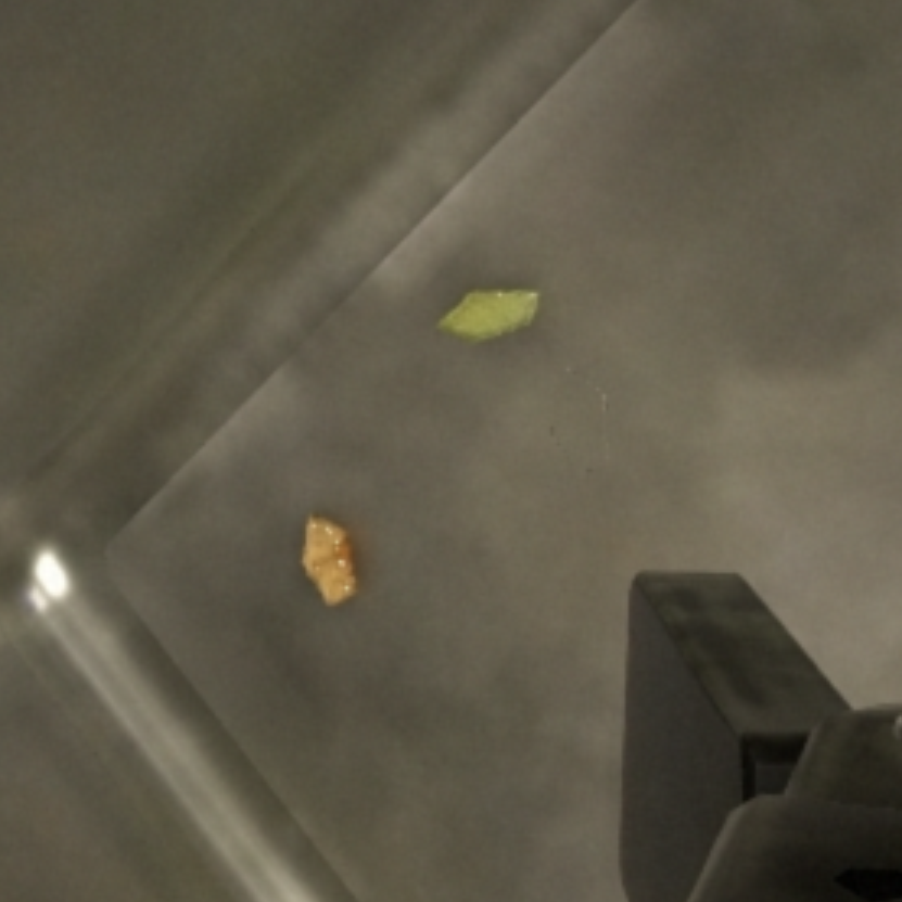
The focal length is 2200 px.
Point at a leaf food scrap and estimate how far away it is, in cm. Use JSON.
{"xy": [496, 310], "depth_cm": 42.9}
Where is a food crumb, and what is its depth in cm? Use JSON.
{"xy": [324, 571], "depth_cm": 46.4}
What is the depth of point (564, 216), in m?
0.419
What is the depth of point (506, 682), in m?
0.453
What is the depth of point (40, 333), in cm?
40.3
